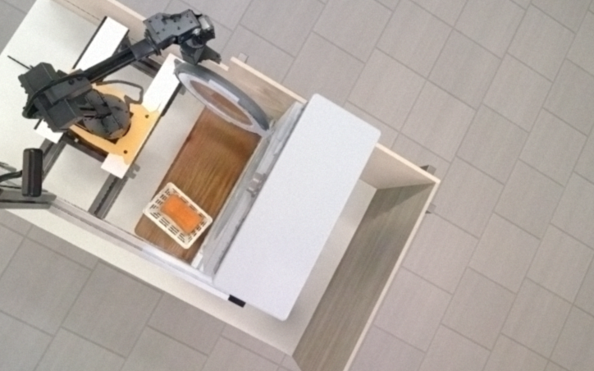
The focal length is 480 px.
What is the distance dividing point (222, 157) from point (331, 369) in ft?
1.962

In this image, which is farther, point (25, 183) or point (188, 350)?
point (188, 350)

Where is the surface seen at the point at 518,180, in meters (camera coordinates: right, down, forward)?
(1.115, -0.027, 2.433)

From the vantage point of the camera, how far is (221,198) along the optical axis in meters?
1.273

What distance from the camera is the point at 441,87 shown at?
2.375m

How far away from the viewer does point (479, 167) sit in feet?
7.854

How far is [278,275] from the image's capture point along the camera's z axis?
0.812 meters

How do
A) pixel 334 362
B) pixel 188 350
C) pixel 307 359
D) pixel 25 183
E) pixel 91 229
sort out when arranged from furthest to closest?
pixel 188 350, pixel 307 359, pixel 91 229, pixel 334 362, pixel 25 183

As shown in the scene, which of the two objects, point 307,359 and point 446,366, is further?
point 446,366

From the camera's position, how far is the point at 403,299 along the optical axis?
7.476 ft

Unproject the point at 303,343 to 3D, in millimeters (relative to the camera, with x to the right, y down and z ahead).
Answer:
(17, 443, 1342)

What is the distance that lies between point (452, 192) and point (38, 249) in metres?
1.891

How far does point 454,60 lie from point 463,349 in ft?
4.645

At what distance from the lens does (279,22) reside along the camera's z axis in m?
2.225

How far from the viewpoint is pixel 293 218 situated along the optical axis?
82.2 centimetres

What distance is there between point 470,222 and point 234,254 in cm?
184.0

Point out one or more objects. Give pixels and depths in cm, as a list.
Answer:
- white plastic basket (171, 190): 122.3 cm
- washing machine door (235, 103): 98.2 cm

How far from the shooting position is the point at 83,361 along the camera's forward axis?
1.981 metres
